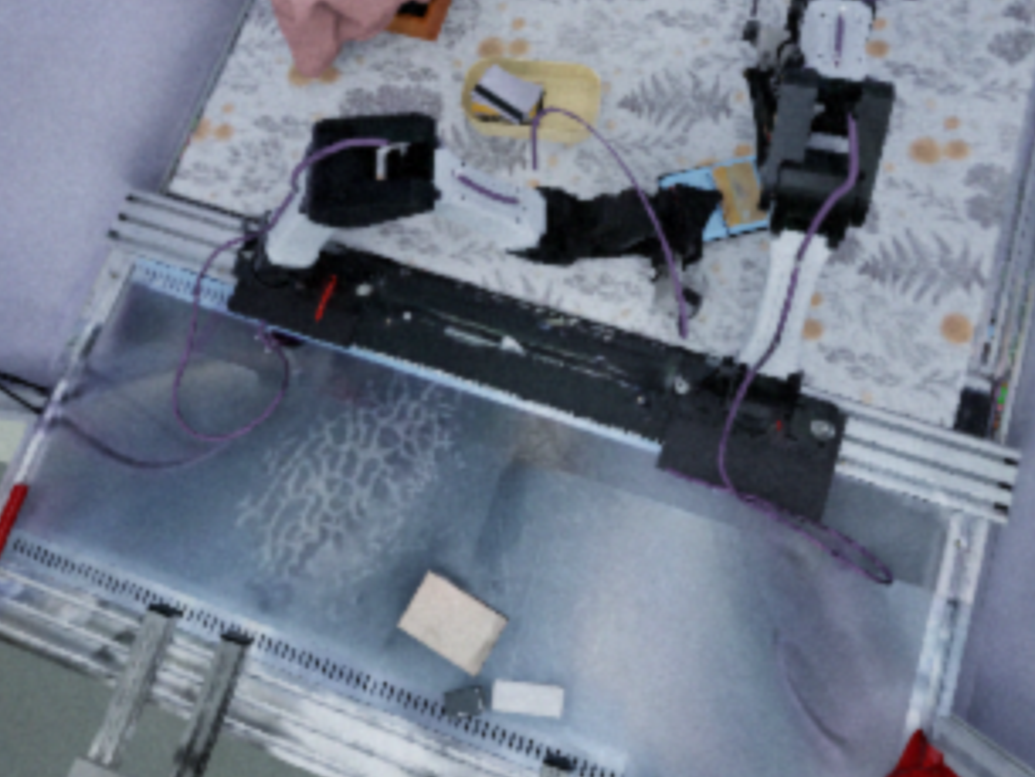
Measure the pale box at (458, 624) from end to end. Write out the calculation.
Real size ≈ 11.2 cm
Opposite edges: (414, 597), (494, 647)
Apparent size = sqrt((494 - 414)^2 + (647 - 597)^2) = 94 px
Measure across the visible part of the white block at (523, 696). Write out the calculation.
Real size ≈ 8.3 cm
Opposite edges: (492, 693), (563, 701)
Apparent size = sqrt((563 - 492)^2 + (701 - 693)^2) = 71 px
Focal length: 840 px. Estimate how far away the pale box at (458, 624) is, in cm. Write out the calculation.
Distance = focal length * real size / apparent size = 840 * 11.2 / 94 = 100.1 cm
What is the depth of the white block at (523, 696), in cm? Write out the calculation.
Distance = focal length * real size / apparent size = 840 * 8.3 / 71 = 98.2 cm
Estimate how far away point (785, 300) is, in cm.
80.1
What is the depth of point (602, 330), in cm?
108.7
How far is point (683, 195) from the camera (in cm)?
106.1
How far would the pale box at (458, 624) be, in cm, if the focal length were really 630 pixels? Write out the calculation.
Distance = focal length * real size / apparent size = 630 * 11.2 / 94 = 75.1 cm
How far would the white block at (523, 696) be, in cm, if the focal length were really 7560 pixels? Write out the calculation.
Distance = focal length * real size / apparent size = 7560 * 8.3 / 71 = 883.8 cm
